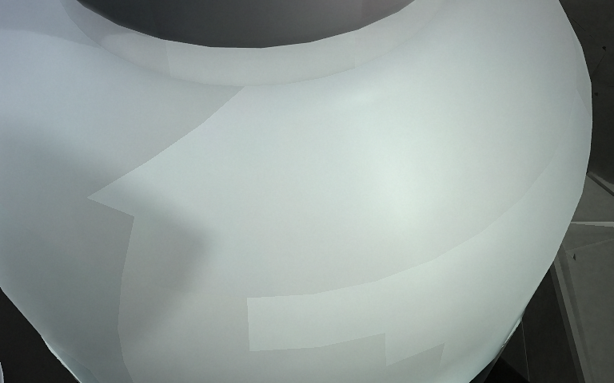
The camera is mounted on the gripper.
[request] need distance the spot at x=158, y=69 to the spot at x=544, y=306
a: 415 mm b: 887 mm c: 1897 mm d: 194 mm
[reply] a
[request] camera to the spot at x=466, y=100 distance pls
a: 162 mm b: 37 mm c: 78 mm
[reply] b
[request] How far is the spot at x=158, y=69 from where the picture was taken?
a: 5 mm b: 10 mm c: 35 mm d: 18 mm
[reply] c
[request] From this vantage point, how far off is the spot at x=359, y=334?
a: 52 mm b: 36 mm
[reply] b
